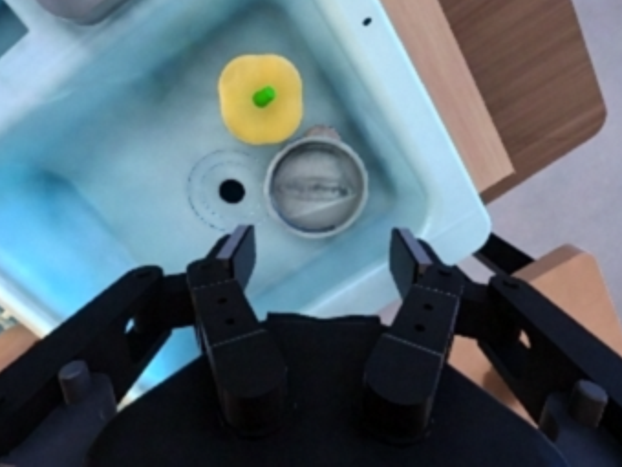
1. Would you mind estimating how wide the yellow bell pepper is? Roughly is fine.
The estimated width of the yellow bell pepper is 4 cm.
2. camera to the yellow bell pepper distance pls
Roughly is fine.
The z-distance from the camera to the yellow bell pepper is 15 cm.
